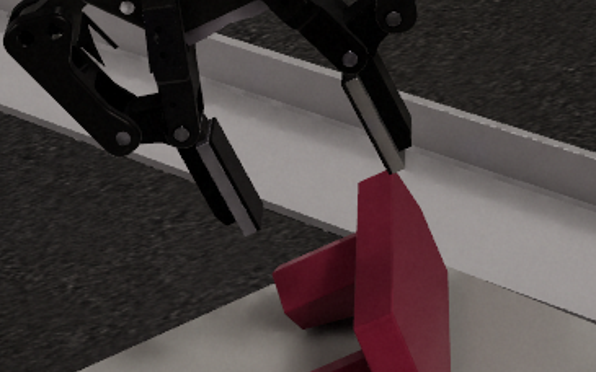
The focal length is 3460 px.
the surface at (x=294, y=345) range from camera: 1.25 m
spatial distance the red bracket at (x=415, y=345) to the surface at (x=389, y=247): 0.05 m
the red bracket at (x=415, y=345) depth estimate: 1.15 m
the surface at (x=573, y=237) camera distance: 1.43 m
depth of the surface at (x=539, y=299): 1.37 m
closest to lens, the surface at (x=389, y=247) or the surface at (x=536, y=183): The surface at (x=389, y=247)
farther of the surface at (x=351, y=296) and the surface at (x=93, y=332): The surface at (x=93, y=332)
distance from the surface at (x=539, y=299) to the surface at (x=93, y=332): 1.73 m
